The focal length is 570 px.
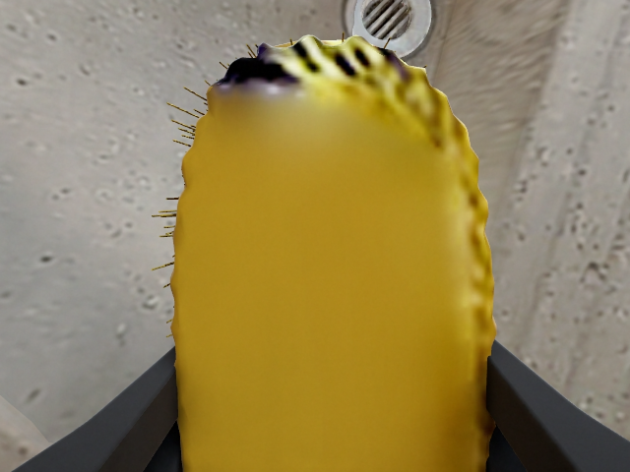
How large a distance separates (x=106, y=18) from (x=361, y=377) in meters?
0.278

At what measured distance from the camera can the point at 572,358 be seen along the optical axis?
22.6cm

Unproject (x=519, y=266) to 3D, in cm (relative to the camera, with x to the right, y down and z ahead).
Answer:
(8.3, 1.3, 22.9)

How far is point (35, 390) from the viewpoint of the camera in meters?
0.188

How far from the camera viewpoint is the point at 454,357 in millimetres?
97

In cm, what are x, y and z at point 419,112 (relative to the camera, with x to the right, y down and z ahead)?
(1.7, -2.0, 9.3)

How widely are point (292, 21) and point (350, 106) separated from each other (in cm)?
30.1

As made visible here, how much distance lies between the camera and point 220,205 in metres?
0.096

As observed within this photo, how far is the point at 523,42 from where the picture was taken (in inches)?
9.91

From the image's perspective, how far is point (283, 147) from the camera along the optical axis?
0.310 feet

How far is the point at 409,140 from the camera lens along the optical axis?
93 mm

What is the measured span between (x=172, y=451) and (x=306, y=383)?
1.14 inches

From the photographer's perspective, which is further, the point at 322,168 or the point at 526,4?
the point at 526,4

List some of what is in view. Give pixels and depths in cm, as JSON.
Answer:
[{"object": "yellow scrubber", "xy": [280, 278], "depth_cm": 9.7}]

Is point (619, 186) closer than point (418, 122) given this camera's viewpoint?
No

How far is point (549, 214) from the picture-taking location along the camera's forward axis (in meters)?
0.226

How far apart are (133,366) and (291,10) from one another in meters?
0.250

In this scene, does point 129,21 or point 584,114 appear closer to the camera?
point 584,114
